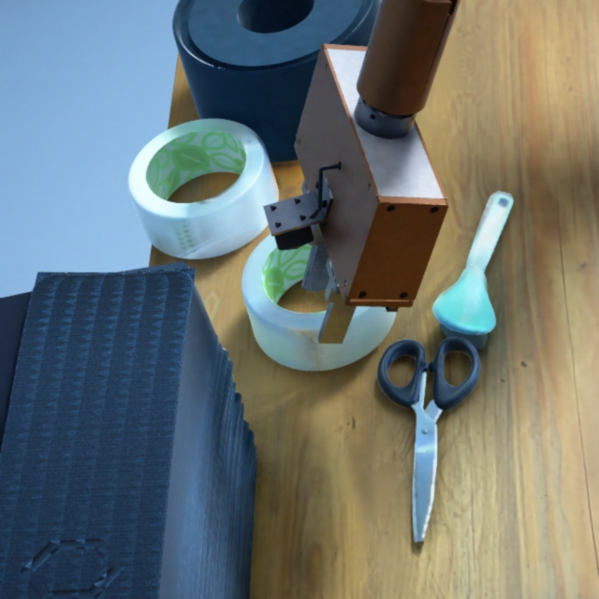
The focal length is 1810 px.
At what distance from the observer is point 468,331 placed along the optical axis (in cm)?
121.1

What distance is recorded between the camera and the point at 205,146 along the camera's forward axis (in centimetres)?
137.8

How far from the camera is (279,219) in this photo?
1135 millimetres

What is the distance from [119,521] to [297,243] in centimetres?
26.7

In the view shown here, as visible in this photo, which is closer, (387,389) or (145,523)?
(145,523)

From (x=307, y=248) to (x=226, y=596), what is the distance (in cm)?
30.7

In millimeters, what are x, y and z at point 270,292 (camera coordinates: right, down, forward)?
(-20, -5, 1276)

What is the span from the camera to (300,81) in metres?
1.331

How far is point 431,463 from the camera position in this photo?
45.65 inches

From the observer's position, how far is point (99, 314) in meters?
1.044

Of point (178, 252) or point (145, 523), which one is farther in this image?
point (178, 252)

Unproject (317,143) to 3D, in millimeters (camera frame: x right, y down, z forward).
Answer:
(12, -99, 1150)

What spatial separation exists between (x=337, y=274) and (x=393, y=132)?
9.4cm

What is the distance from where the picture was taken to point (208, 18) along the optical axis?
1386 mm

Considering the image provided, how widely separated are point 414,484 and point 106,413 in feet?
0.813

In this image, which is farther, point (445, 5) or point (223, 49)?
point (223, 49)

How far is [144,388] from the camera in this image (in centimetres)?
99.9
